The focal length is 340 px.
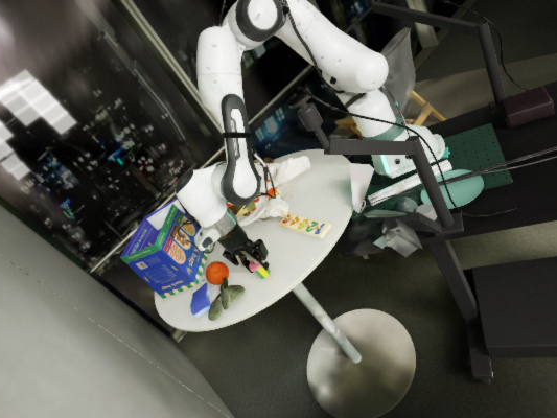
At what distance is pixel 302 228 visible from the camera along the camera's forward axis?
1092 mm

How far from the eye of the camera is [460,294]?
4.690ft

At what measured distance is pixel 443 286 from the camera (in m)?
1.90

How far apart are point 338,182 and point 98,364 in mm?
970

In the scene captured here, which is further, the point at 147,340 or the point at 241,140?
the point at 147,340

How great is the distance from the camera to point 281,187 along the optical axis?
4.611 feet

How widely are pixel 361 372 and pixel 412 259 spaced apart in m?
0.76

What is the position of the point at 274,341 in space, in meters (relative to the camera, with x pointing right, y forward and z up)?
(-0.029, 2.270, -0.876)

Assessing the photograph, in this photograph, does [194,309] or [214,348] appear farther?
[214,348]

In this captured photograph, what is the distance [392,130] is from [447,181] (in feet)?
0.71

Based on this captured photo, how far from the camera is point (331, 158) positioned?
4.461 feet

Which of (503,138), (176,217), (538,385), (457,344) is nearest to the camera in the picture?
(503,138)

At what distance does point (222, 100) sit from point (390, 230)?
56.1 cm

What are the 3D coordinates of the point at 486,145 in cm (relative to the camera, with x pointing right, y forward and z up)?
(63.5, 106.2, 19.3)

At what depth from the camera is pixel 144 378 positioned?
1.29 meters

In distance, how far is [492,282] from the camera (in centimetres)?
153.6

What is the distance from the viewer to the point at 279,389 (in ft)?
6.51
